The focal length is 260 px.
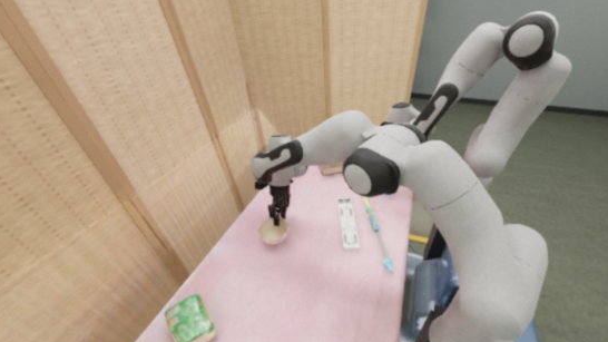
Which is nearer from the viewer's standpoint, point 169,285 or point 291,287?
point 291,287

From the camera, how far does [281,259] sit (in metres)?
0.93

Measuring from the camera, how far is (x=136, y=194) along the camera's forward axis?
1.01m

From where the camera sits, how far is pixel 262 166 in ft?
2.54

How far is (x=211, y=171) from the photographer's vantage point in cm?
134.5

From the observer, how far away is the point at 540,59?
0.56m

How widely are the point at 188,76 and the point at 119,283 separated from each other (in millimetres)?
837

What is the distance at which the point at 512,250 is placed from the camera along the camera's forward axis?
42.1 cm

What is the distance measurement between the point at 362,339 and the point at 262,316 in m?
0.30

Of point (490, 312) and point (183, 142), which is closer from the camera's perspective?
point (490, 312)

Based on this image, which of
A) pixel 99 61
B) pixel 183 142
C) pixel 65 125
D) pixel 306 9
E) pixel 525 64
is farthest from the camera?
pixel 306 9

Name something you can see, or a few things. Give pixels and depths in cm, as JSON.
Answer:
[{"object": "beige bowl", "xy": [265, 234], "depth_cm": 101.1}, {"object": "foldable laptop stand", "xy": [349, 238], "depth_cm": 94.3}]

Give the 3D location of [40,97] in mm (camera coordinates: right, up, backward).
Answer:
(-661, 182, -759)

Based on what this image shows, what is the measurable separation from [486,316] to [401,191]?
0.82m

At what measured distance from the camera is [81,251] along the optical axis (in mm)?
883

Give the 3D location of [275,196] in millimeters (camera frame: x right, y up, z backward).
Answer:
(-92, -99, -952)

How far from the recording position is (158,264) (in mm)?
1134

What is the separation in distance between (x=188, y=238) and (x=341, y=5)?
4.696 feet
